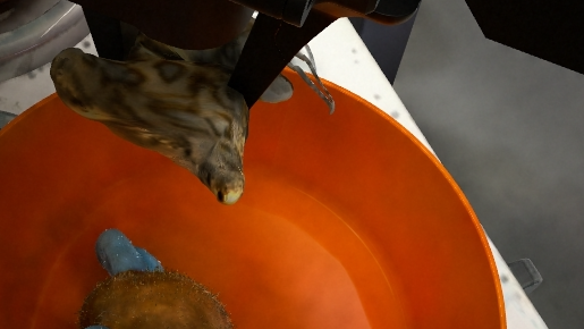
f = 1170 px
Question: What depth would a depth sensor at the camera report for the point at [34, 90]?
1: 0.257 m 2: 0.400 m
Answer: 2: 0.400 m

Question: What's the distance from my viewpoint to the point at [522, 317]?
1: 0.992 m 2: 0.615 m 3: 0.382 m 4: 1.599 m
Answer: 3: 0.382 m

Question: how far apart the point at [34, 90] and the point at [449, 188]
1: 0.293 m 2: 0.152 m
Answer: 2: 0.152 m

Question: Which would the camera see as farther away: the point at [108, 183] or the point at [473, 95]?
1: the point at [108, 183] 2: the point at [473, 95]
Answer: 2: the point at [473, 95]

Question: Determine whether the point at [361, 161] is located at a distance greater than 0.3 m from the camera.
1: No 2: Yes
Answer: 2: Yes

